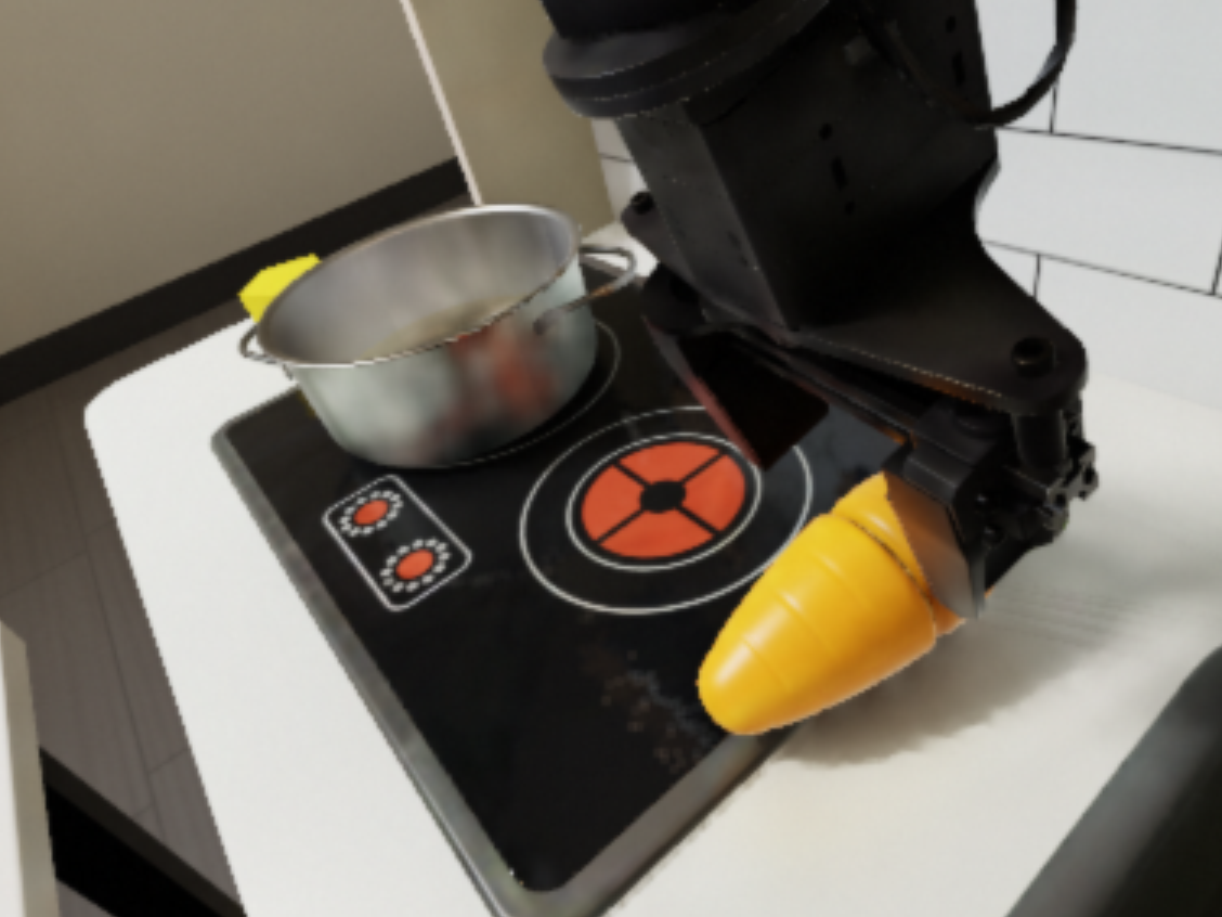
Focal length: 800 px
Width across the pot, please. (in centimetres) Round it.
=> 12 cm.
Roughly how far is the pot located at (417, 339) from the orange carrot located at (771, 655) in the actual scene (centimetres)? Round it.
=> 25 cm.
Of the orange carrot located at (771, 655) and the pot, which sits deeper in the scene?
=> The pot.
